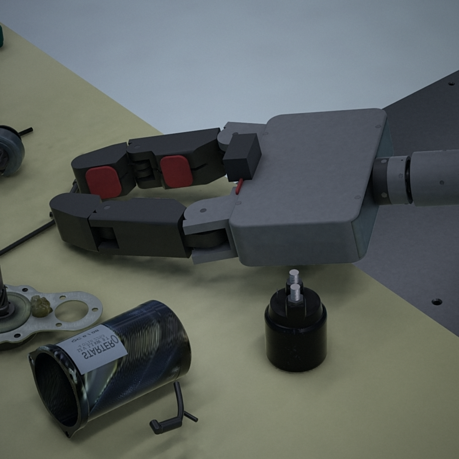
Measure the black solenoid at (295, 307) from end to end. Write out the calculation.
Real size ≈ 8.6 cm
Endpoints: (295, 269), (296, 372)
Size in pixels = sqrt((296 - 295)^2 + (372 - 269)^2) = 103 px
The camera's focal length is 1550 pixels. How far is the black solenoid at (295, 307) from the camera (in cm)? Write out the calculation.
Depth = focal length * real size / size in pixels = 1550 * 8.6 / 103 = 129.4 cm
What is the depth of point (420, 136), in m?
2.110
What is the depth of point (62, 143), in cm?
157.3
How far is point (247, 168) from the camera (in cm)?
135.6
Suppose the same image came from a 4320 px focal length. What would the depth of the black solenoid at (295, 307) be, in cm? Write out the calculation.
Depth = focal length * real size / size in pixels = 4320 * 8.6 / 103 = 360.7 cm
